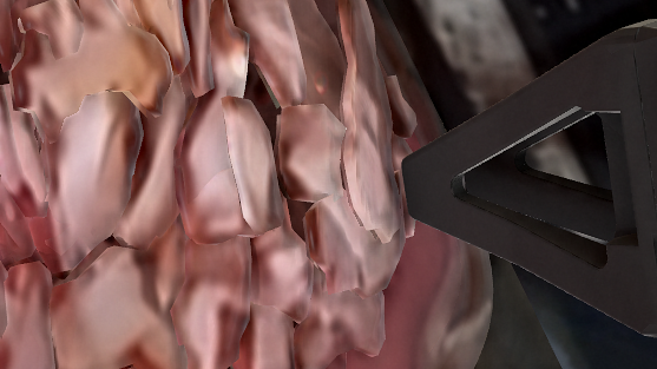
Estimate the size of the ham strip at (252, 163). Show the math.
Physical size ≈ 3.0 cm
Endpoints: (241, 98), (265, 232)
Size in the image = √((265 − 241)² + (232 − 98)²) = 136 px
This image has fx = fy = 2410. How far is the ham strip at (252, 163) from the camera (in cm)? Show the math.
Depth = focal length × physical size / size in the image = 2410 × 3.0 / 136 = 53.2 cm
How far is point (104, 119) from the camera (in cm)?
49.8
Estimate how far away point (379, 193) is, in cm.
55.7
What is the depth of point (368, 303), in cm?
57.1
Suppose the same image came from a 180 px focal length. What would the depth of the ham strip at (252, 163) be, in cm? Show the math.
Depth = focal length × physical size / size in the image = 180 × 3.0 / 136 = 4.0 cm
